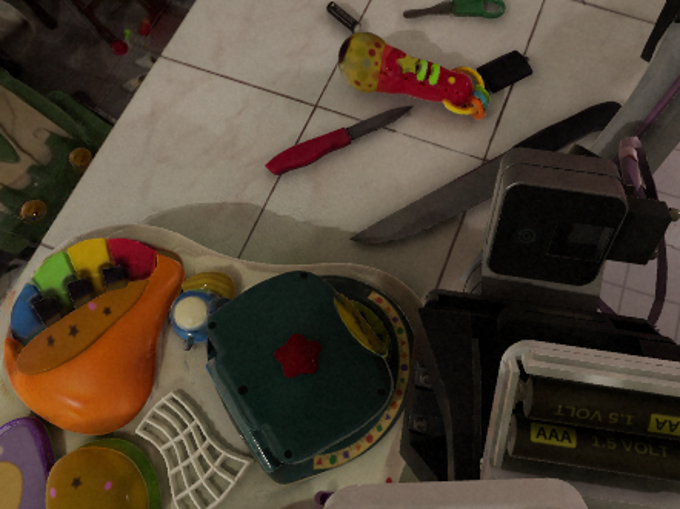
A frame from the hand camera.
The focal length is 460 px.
- What depth would a depth sensor at the camera report for the black cover at column 496, row 79? No need to be exact. Tell me briefly.
- Roughly 52 cm from the viewpoint.
- How far away from the viewer does the green handled scissors at column 473, row 8 sit? No need to be exact. Tell me briefly.
- 56 cm or so.
- Please estimate how far the large black handled knife at column 443, row 202 lies from the black cover at column 496, row 79. No need to be exact. Tell me briefly.
- ~17 cm
